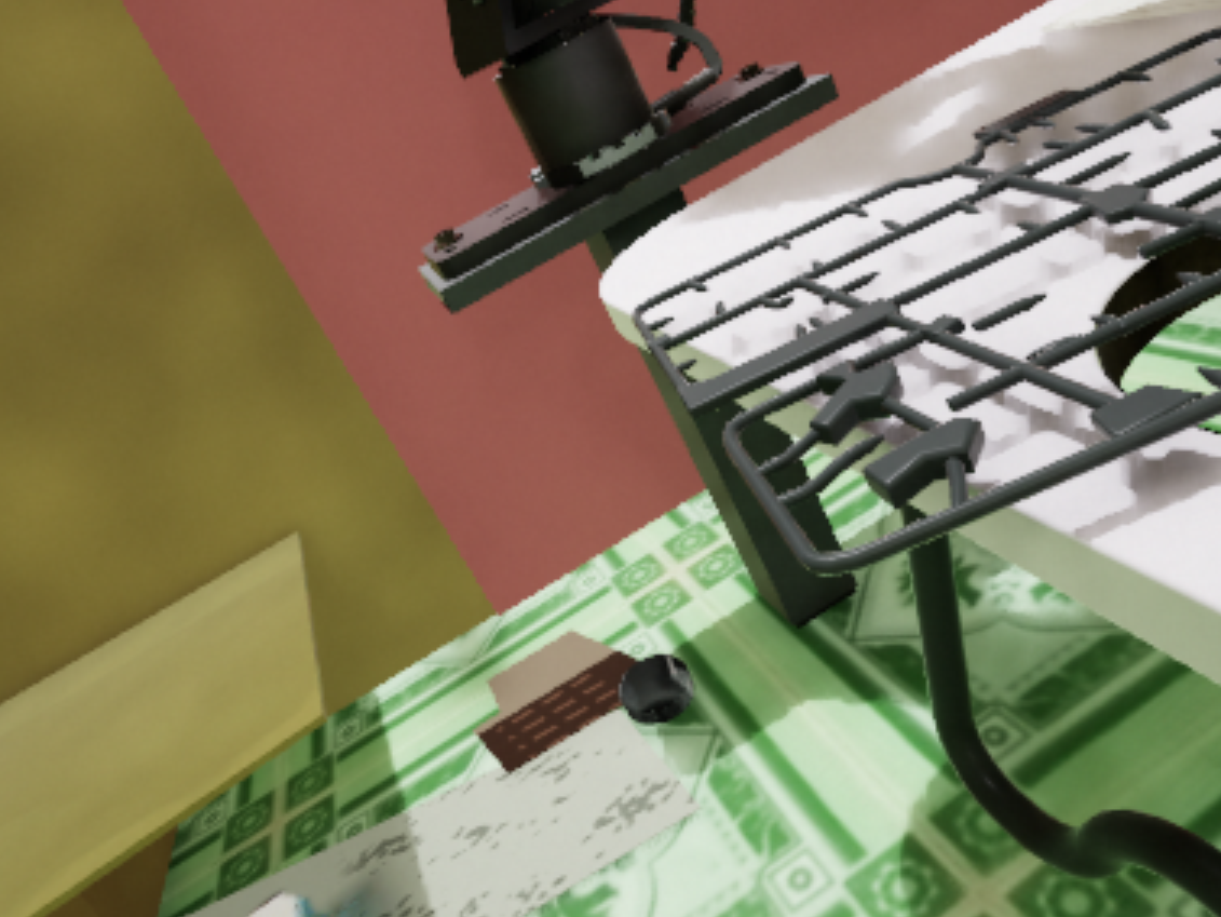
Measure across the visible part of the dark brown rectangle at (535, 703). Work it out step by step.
True size: about 10.2 cm
Opposite edges: (479, 738), (621, 651)
Size in pixels = sqrt((621 - 479)^2 + (738 - 651)^2) = 167 px
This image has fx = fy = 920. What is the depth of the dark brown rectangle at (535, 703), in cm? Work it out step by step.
Depth = focal length * true size / size in pixels = 920 * 10.2 / 167 = 56.2 cm
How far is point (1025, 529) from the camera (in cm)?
12.5
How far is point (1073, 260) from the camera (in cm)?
17.6
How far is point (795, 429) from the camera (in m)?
0.190
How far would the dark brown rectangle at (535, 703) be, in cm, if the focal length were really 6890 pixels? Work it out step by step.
Depth = focal length * true size / size in pixels = 6890 * 10.2 / 167 = 420.8 cm
